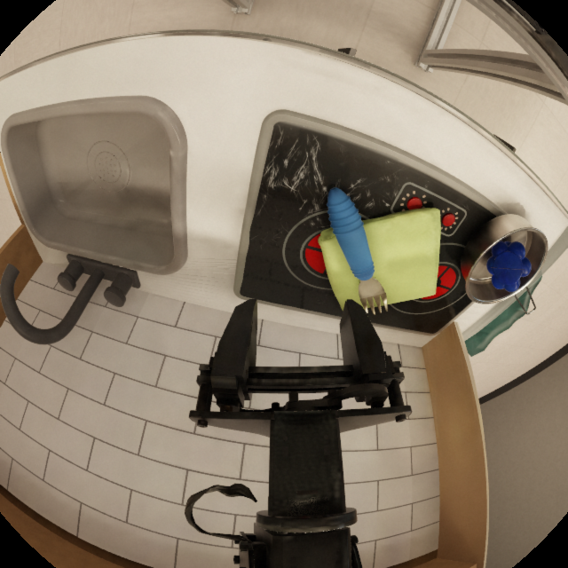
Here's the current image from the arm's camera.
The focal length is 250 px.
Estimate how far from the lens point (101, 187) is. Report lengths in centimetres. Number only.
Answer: 22.8
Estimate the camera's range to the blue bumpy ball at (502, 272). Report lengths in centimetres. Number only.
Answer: 16.4
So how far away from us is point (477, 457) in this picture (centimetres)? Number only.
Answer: 16.9
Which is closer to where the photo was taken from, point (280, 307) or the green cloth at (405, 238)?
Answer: green cloth at (405, 238)
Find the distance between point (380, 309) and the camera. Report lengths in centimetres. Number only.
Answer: 23.9
